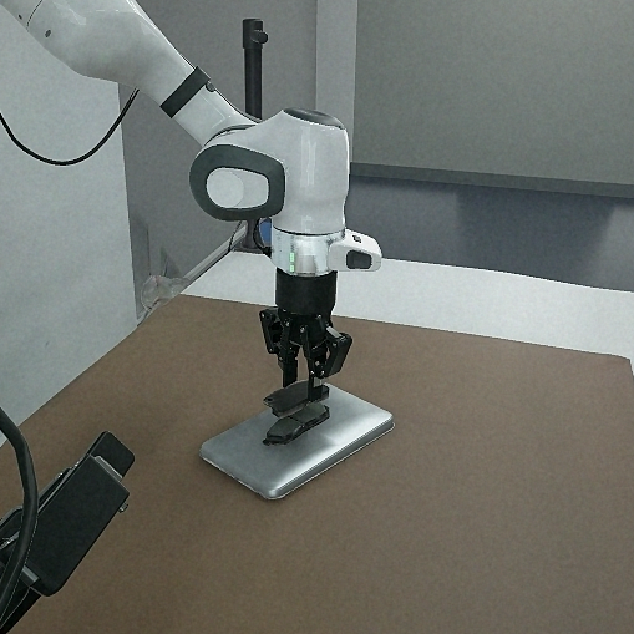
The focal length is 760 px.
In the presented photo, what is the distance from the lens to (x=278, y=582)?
75.6cm

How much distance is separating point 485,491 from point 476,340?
410 mm

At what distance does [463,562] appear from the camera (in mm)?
784

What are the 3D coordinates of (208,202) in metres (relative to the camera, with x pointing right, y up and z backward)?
(-0.120, 0.127, -0.842)

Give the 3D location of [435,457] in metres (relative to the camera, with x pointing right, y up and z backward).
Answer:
(0.149, -0.178, -0.953)

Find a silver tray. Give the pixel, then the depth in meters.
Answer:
(353, 435), 0.968 meters

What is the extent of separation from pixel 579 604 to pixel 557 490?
0.185 m

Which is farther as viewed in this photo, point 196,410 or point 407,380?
point 407,380

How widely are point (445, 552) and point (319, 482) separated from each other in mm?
177

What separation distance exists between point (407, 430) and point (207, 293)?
22.43 inches

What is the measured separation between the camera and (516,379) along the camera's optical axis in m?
1.146

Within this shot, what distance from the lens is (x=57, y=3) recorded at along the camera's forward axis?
30.27 inches

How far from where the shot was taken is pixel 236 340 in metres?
1.246

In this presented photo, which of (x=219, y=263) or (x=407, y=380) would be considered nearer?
(x=407, y=380)

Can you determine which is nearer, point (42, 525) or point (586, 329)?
point (42, 525)

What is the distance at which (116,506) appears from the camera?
1.064ft

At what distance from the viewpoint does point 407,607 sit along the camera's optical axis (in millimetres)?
728

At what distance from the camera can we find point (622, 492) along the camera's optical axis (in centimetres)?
89.8
